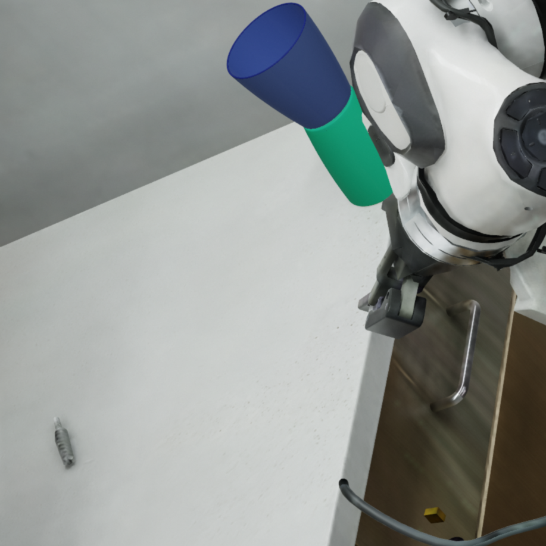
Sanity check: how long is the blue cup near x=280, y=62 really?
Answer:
Measured along its longest side, the blue cup near x=280, y=62 is about 0.1 metres.
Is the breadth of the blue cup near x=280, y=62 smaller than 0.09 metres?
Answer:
Yep.
